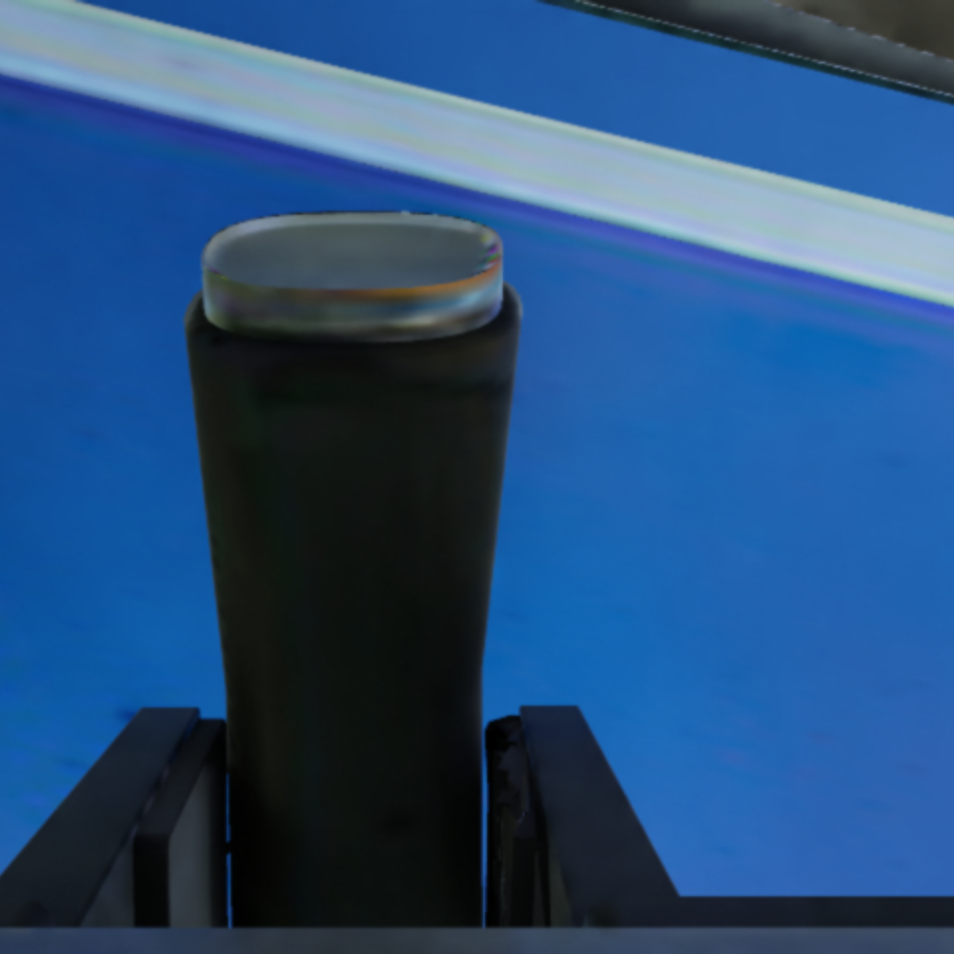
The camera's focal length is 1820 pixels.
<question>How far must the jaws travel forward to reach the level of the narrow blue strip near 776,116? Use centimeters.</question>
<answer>5.3 cm</answer>
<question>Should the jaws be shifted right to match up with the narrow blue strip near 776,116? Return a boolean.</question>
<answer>true</answer>
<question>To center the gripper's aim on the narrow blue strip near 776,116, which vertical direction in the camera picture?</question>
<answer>up</answer>
